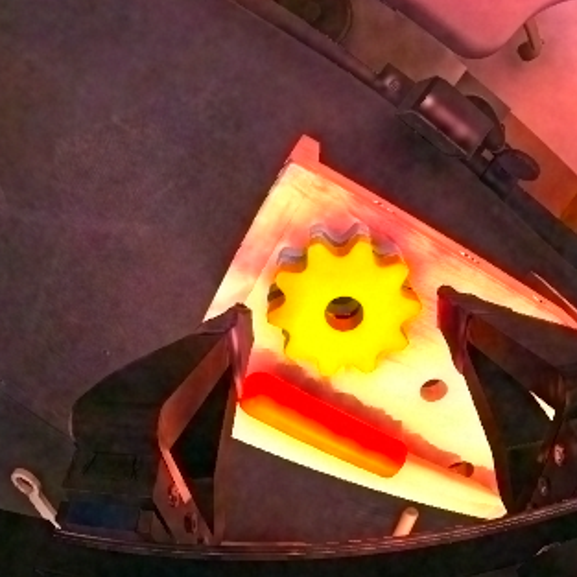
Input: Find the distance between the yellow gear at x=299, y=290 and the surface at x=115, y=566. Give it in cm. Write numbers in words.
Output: Eleven centimetres.
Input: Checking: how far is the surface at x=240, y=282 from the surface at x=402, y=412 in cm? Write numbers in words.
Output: Nine centimetres.
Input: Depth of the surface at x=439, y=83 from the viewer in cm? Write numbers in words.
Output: Twenty centimetres.
